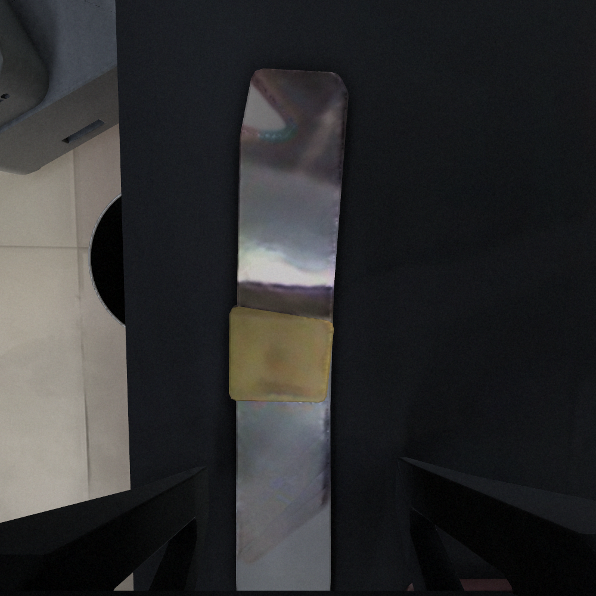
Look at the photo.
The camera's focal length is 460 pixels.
The silver metal strip at (304, 103) sits 0.11 m from the camera.
The depth of the surface at (279, 527) is 0.13 m.
From the viewpoint of this photo, the surface at (294, 193) is 0.12 m away.
The surface at (196, 468) appears at a camera distance of 0.12 m.
The depth of the surface at (413, 520) is 0.11 m.
